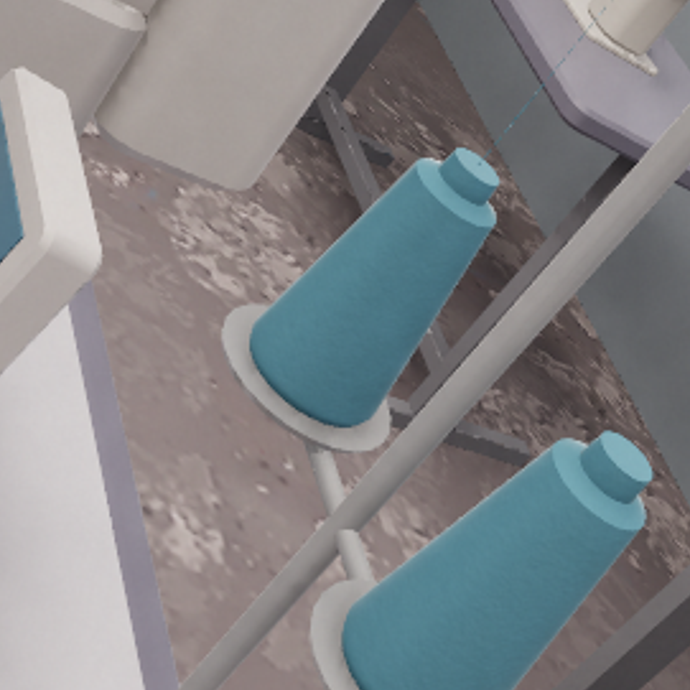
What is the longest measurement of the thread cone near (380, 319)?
approx. 4.9 inches

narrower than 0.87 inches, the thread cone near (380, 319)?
nope

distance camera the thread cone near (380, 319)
approx. 23.3 inches

